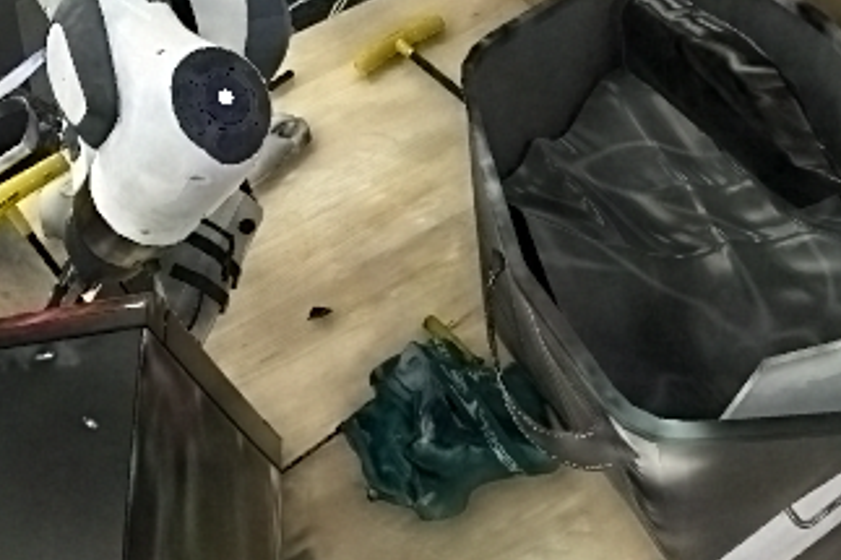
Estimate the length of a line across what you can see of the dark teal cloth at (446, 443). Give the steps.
Real span: about 13.6 cm
Opposite edges: (403, 351), (471, 497)
Span in pixels = sqrt((471 - 403)^2 + (497 - 351)^2) = 161 px
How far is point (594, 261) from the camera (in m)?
0.52
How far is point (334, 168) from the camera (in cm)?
92.8
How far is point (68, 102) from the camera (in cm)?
50.9
